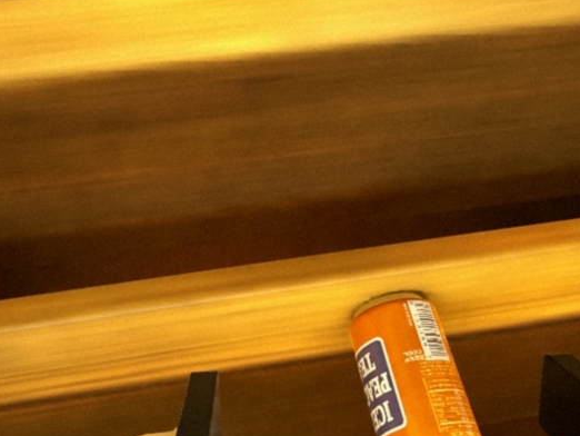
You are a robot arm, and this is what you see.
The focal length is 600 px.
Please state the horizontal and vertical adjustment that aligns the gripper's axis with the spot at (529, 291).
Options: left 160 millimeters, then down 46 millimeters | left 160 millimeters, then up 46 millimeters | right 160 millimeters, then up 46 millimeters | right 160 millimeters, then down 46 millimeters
right 160 millimeters, then down 46 millimeters
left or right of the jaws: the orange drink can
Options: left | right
right
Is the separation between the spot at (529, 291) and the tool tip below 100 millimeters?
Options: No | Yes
No
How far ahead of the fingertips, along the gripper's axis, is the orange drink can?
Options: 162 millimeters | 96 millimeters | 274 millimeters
162 millimeters
